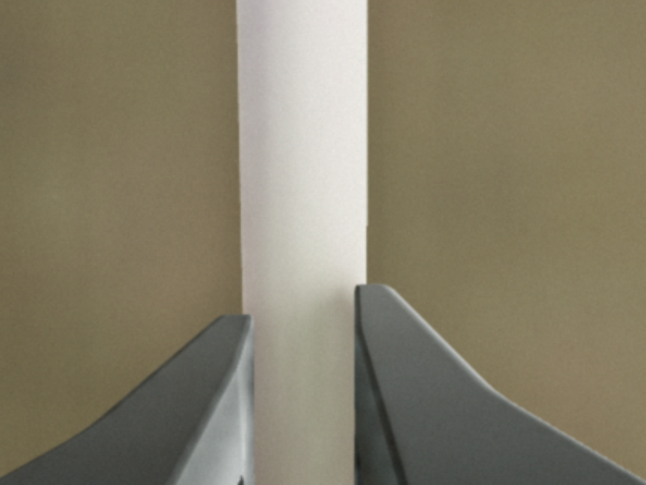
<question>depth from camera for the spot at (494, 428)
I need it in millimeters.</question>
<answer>Around 70 mm</answer>
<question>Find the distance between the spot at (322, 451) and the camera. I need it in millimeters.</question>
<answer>Around 111 mm</answer>
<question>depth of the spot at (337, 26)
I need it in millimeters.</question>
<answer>Around 111 mm</answer>
